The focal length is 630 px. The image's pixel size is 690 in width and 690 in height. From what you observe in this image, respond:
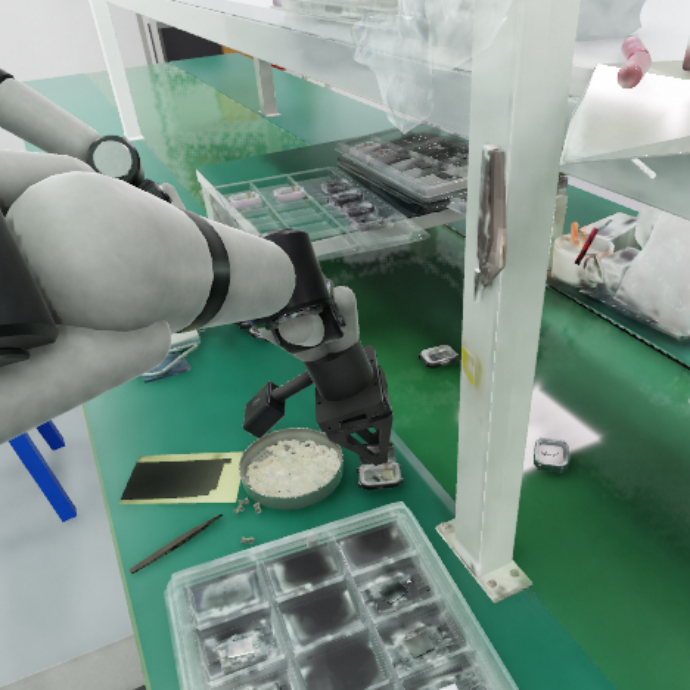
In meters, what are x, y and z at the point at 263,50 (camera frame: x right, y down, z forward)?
(-0.097, -0.349, 0.810)

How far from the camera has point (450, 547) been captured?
0.591 m

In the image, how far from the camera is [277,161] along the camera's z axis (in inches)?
48.01

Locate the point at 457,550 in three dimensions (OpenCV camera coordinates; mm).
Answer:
(109, 199, 581)

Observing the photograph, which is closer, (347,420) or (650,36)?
(650,36)

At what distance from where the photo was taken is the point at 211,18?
0.975 metres

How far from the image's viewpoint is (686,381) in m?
0.799

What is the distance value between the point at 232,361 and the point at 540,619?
1.822 feet

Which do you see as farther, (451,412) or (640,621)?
(451,412)

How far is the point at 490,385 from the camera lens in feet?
1.472

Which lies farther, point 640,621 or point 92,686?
point 92,686

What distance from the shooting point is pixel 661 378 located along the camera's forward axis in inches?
31.82

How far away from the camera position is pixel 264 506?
65.8 cm

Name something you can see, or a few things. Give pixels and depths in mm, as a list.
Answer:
- white sheet (687,120): 269 mm

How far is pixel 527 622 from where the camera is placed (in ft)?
1.692

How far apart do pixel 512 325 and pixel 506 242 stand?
64mm

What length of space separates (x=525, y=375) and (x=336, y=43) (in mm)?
367

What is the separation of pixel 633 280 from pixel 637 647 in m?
0.596
